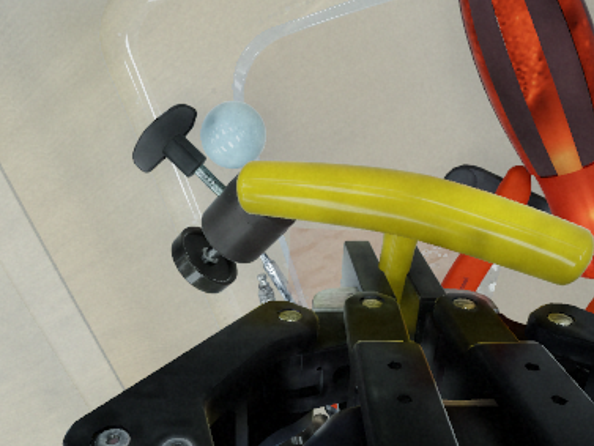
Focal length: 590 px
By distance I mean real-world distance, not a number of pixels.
| measured distance point (547, 230) to point (536, 435) | 56 mm |
| measured distance the yellow hex key at (514, 229) to the small pale blue ball at (230, 144) | 108 mm |
| measured distance point (383, 185) to point (564, 360) | 53 mm |
| measured distance point (147, 426) to point (386, 213) | 74 mm |
| sensor-to-yellow hex key at (514, 229) distance | 131 mm |
| the small pale blue ball at (230, 144) depth (from camera) | 208 mm |
| camera distance point (386, 213) minus point (536, 435) | 52 mm |
| point (547, 230) observed depth | 130 mm |
